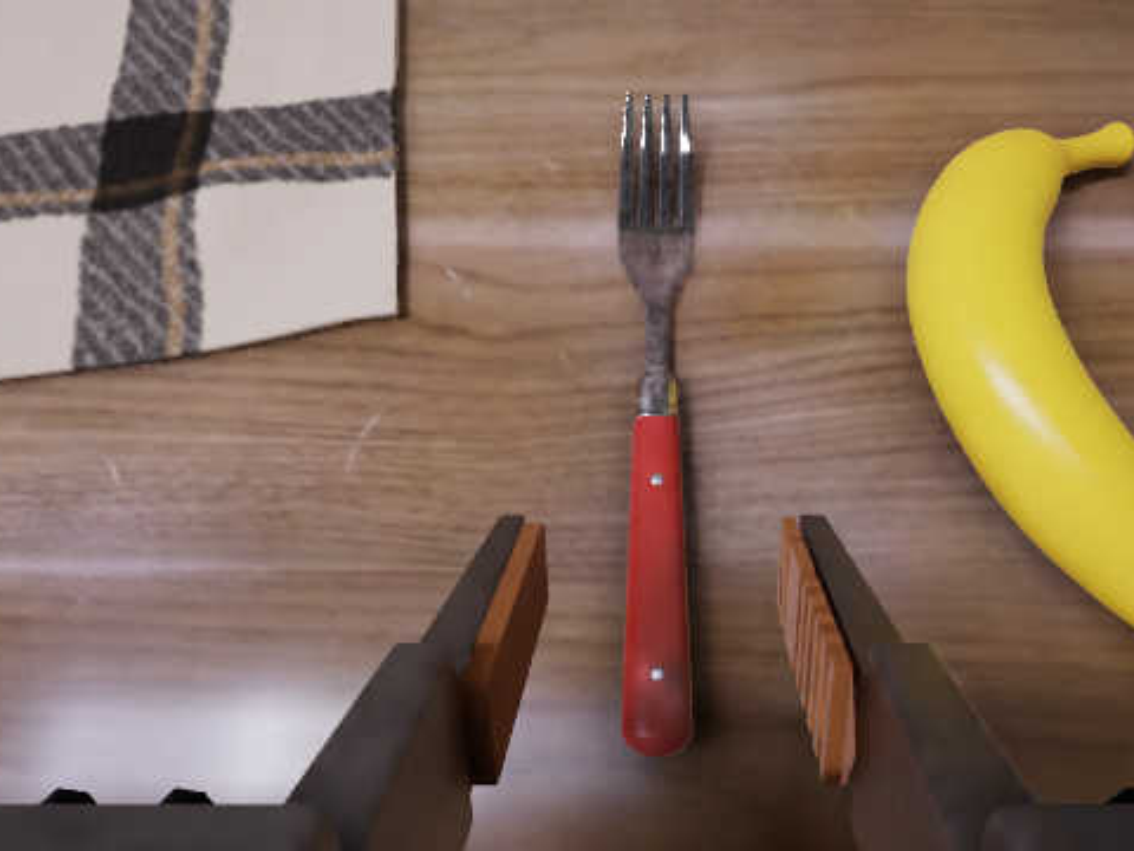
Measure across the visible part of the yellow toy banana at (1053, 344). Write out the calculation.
True size: about 13.8 cm
Edge pixels: (997, 135), (1130, 623)
Size in the image = sqrt((1130 - 997)^2 + (623 - 135)^2) = 506 px
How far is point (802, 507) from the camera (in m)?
0.204
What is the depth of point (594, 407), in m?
0.214
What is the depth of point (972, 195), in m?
0.202
